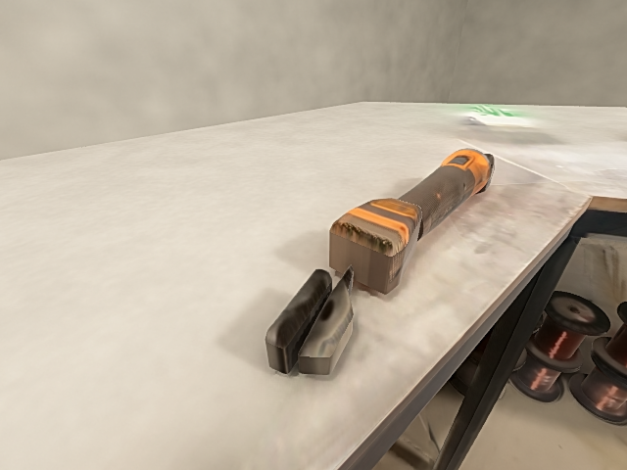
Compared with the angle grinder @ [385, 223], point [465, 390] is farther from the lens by 98.1 centimeters.
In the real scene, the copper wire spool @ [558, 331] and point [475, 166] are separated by 104.4 centimeters, point to point.
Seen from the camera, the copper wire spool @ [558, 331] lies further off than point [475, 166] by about 67.6 centimeters.
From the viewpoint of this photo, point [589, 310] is 106.1 centimeters away.
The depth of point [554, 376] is 116.8 centimeters.
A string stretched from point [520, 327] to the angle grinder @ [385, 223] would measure 51.0 centimeters.
